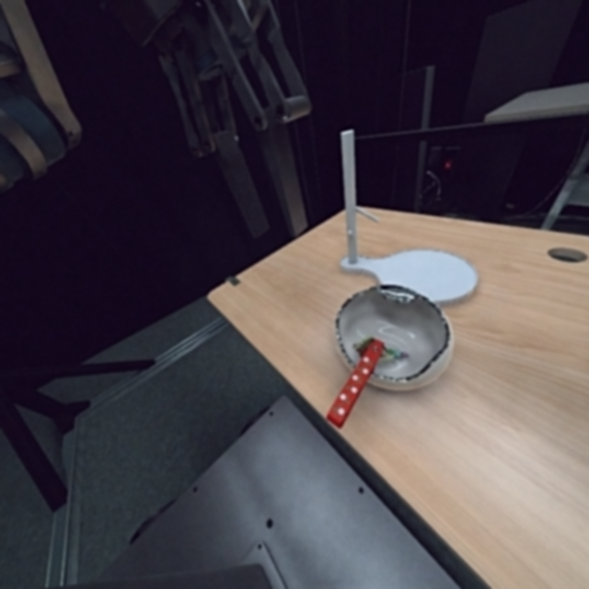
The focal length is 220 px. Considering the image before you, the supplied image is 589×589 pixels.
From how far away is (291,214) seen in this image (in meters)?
0.180

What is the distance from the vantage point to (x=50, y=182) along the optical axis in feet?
3.384

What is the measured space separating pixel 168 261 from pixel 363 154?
1598 millimetres

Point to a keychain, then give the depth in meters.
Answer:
(375,352), 0.260 meters

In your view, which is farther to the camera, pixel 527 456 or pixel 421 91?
pixel 421 91

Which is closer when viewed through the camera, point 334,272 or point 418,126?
point 334,272

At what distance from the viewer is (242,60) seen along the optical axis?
1.126 metres

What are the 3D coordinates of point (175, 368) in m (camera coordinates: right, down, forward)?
(-0.663, 0.412, 1.206)

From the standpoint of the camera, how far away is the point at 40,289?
1156 millimetres

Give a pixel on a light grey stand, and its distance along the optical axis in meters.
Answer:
[413, 271], 0.430 meters

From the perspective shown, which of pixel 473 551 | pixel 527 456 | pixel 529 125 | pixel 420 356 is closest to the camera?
pixel 473 551

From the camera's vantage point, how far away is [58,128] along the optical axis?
0.221 meters

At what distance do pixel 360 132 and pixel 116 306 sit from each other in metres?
2.014

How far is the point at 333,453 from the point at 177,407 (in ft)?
2.790

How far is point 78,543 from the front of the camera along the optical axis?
72.6 centimetres

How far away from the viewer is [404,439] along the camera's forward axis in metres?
0.244

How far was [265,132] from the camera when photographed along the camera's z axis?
0.146 m

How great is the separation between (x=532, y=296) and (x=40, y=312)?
6.437 ft

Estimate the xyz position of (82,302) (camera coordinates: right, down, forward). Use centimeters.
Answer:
(-124.9, 4.6, 127.6)
